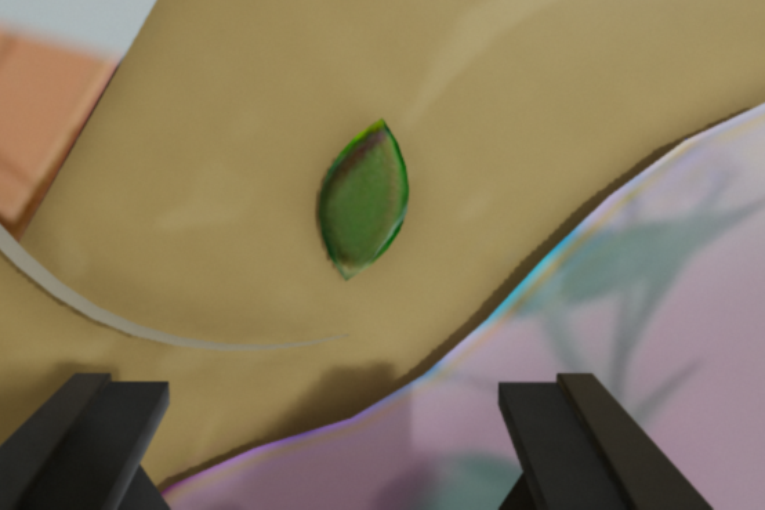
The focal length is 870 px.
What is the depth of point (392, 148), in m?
0.17
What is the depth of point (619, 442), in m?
0.09
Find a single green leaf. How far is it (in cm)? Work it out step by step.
Location: (348, 217)
Edge pixels: (320, 227), (407, 172)
Apparent size = √((407 − 320)² + (227 − 172)²) = 103 px
Real size ≈ 2.0 cm
Distance from the camera = focal length × real size ÷ apparent size = 870 × 2.0 ÷ 103 = 16.9 cm
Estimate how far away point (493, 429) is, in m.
0.17
